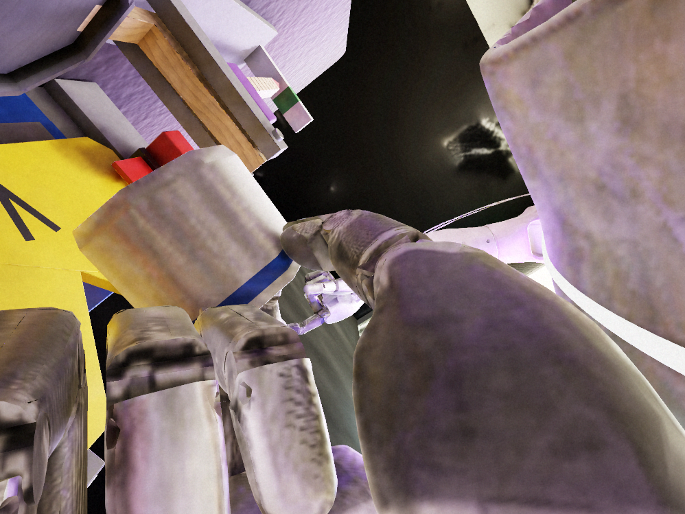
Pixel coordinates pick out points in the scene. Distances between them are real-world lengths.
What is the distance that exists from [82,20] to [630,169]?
0.208 m

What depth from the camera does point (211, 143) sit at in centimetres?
19.1

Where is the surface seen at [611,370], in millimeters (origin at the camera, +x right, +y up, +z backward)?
(32, -14, -41)

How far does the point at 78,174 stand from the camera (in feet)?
0.584

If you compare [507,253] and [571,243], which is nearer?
[571,243]

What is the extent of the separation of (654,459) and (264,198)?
126 mm

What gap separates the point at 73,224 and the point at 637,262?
0.797ft

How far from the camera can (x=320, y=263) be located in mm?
116

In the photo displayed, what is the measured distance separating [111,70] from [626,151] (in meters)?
0.290

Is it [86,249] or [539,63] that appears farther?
[539,63]

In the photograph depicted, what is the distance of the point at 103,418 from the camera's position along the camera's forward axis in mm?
131

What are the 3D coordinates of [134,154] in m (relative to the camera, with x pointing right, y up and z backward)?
(-0.129, 0.063, -0.212)

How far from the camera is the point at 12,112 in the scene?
17.5cm

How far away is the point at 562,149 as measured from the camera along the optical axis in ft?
0.460

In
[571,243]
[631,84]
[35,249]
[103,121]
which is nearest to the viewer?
[631,84]

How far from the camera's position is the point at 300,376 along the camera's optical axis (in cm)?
6.4

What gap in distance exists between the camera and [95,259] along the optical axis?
0.107 metres

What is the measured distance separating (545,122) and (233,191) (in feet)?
0.418

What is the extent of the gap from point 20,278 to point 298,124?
27.9 cm

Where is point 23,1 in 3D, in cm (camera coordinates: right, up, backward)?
(-10.2, 8.1, -10.9)

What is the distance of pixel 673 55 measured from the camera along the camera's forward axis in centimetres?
8.7

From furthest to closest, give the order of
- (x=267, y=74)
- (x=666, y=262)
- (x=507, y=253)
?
(x=507, y=253), (x=267, y=74), (x=666, y=262)

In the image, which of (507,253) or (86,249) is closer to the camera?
(86,249)
